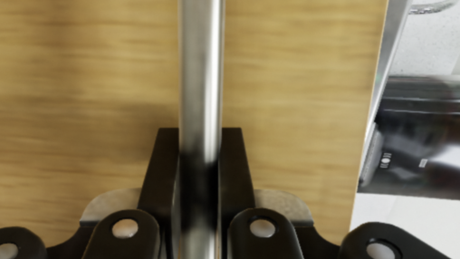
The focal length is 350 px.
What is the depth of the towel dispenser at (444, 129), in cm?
95.7
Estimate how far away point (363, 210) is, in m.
1.308
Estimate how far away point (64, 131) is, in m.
0.126
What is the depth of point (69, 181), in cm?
13.2
